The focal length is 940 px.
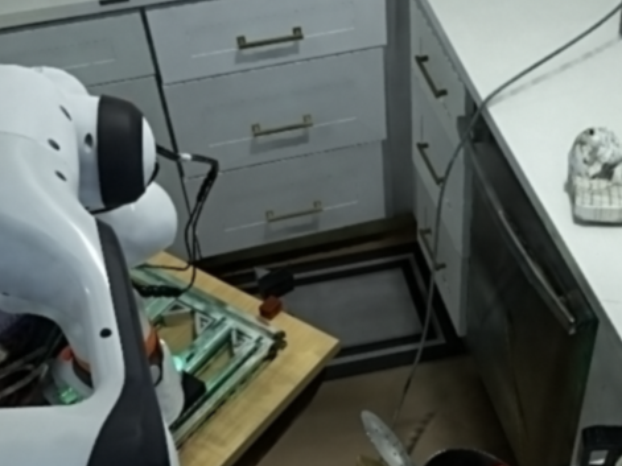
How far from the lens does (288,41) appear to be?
2230 mm

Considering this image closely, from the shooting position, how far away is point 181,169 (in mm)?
2434

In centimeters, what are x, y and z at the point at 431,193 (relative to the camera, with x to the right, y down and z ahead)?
(29.2, -9.4, 228.6)

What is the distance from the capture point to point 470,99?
72.65 inches

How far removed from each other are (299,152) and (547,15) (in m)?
0.780

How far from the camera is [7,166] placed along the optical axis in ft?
2.308

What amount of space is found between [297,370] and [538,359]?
1.633ft

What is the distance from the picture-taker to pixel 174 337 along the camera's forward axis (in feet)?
5.299

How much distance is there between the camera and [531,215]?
1632 millimetres

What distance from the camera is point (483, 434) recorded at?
7.370 feet

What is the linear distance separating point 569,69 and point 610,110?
0.140 metres

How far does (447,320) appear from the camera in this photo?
252.5cm

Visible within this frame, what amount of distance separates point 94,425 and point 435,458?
1.703 feet

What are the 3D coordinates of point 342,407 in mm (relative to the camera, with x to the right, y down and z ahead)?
(80, 439, 2351)

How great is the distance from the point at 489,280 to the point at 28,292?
1408mm

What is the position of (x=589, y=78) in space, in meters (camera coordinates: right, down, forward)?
(0.507, -0.280, 1.718)

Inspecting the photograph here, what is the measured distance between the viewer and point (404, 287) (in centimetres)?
263.0
